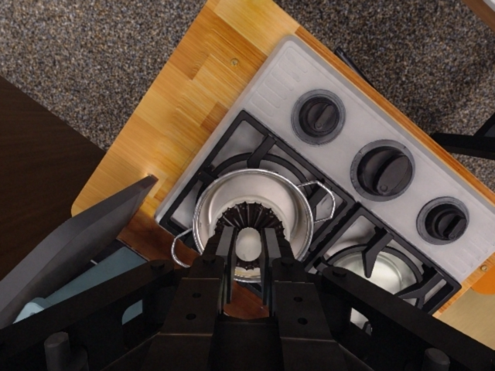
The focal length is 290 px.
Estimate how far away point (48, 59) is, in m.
0.769
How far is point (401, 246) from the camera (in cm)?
27.8
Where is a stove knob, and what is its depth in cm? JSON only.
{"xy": [315, 115], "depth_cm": 24.8}
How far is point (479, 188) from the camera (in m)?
0.286
